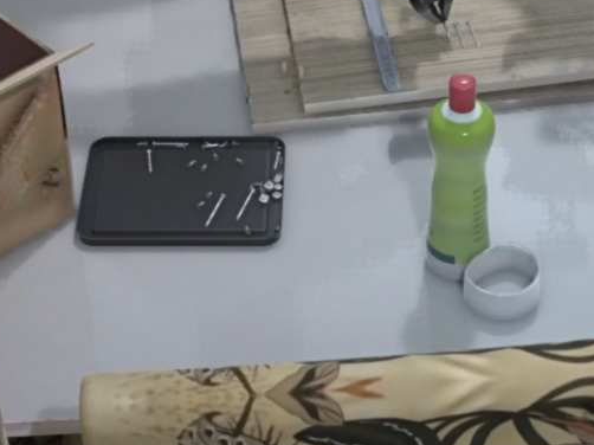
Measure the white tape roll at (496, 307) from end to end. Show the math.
Real size ~ 7.7 cm
Opposite edges: (463, 281), (539, 281)
Size in the image = 539 - 463 = 76 px
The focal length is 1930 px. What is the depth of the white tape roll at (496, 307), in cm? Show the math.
Depth = focal length * real size / size in the image = 1930 * 7.7 / 76 = 195.5 cm
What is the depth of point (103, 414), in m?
1.63
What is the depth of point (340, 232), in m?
2.10
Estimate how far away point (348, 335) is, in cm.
197.4
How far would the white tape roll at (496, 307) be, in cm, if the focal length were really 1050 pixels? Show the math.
Depth = focal length * real size / size in the image = 1050 * 7.7 / 76 = 106.4 cm
